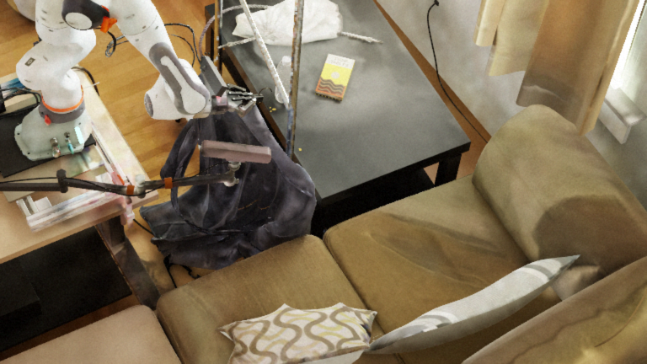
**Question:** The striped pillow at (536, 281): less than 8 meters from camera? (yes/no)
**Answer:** Yes

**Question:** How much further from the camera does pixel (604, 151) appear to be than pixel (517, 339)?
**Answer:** About 0.81 meters

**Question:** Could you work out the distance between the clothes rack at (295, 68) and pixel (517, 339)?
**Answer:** About 0.97 meters

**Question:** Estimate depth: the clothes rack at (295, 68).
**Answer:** About 3.93 meters

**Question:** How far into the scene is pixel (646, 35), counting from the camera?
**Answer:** About 4.11 meters

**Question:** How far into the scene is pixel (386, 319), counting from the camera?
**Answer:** About 4.19 meters

